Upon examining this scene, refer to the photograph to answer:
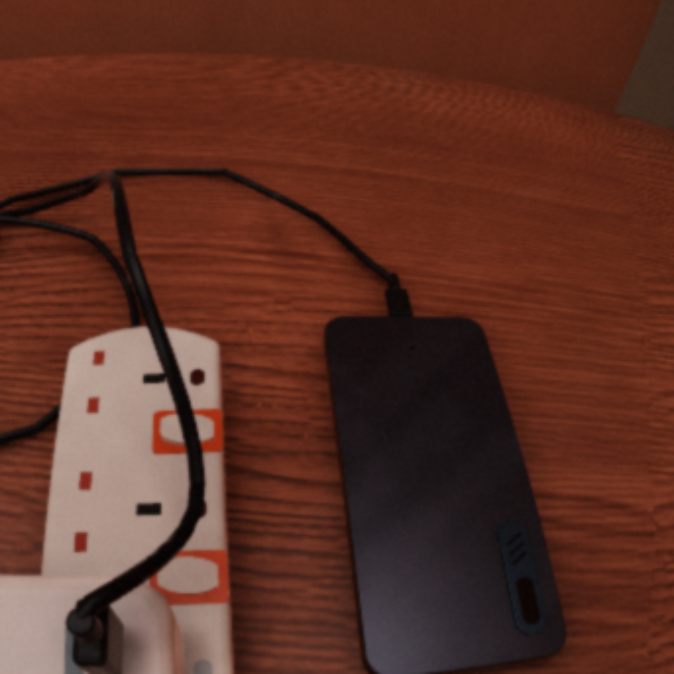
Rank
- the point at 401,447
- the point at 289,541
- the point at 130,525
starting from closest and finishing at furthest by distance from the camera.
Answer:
the point at 130,525
the point at 289,541
the point at 401,447

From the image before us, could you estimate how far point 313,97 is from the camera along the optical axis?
436 millimetres

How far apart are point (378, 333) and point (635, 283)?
6.96 inches

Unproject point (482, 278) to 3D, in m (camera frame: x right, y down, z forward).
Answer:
(0.078, -0.032, 0.323)

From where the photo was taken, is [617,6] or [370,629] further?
[617,6]

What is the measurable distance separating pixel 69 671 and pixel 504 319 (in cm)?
25.1

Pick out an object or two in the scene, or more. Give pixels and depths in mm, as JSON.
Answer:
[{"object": "phone", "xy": [441, 472], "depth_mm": 232}, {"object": "big usb plug", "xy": [103, 631], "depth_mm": 112}, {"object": "black charging cable", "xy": [114, 586], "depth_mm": 114}]

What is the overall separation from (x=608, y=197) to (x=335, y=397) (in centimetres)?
27.5

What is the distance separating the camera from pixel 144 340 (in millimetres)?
231

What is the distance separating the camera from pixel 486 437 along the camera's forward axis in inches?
9.68

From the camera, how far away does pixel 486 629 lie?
0.19 meters

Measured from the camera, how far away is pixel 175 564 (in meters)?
0.17

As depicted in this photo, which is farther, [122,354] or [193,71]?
[193,71]

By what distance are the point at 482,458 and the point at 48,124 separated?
0.36m

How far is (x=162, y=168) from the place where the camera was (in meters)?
0.36

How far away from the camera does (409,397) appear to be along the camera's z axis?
0.834 feet

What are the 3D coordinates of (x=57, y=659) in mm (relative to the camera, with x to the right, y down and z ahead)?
(-67, 77, 123)

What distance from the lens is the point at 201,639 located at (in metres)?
0.16
